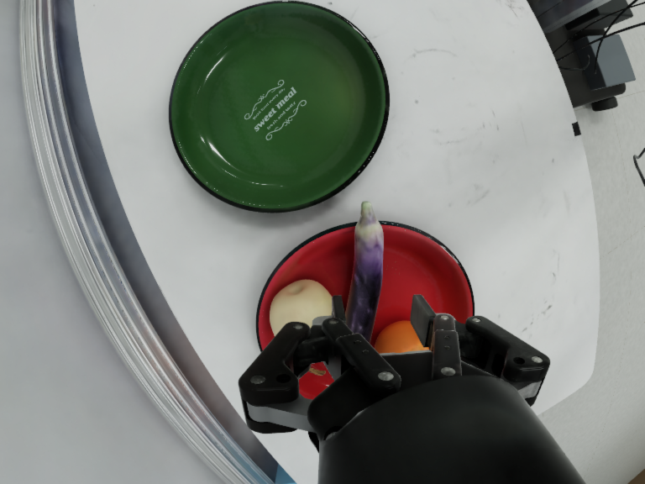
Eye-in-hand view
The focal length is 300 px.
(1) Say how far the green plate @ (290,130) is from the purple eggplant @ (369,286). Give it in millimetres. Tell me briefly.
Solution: Straight line: 175 millimeters.
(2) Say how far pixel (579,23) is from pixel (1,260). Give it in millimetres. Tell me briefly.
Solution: Straight line: 1431 millimeters.
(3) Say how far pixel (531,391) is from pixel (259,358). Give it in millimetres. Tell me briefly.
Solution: Straight line: 125 millimeters.
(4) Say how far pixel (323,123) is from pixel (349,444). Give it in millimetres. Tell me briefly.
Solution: Straight line: 286 millimeters.
